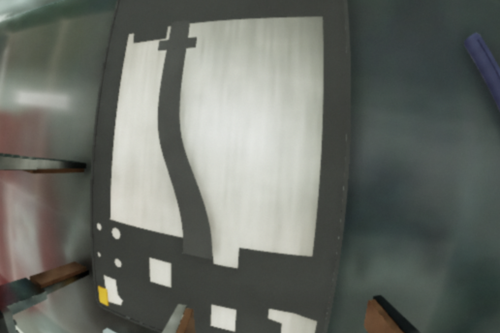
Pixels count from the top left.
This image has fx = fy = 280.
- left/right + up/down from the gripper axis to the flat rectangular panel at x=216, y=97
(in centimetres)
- You'd move 3.2 cm left and 10.2 cm up.
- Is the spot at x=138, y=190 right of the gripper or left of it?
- Left!
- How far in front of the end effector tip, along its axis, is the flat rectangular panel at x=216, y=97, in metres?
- 0.047 m ahead.
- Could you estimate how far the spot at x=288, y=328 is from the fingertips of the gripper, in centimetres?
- The spot at x=288, y=328 is 4.2 cm away.
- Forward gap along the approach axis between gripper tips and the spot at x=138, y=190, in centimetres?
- That'd be 5.7 cm.
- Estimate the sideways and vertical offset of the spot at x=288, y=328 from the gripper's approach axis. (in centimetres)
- It's 0.7 cm right and 2.7 cm down.
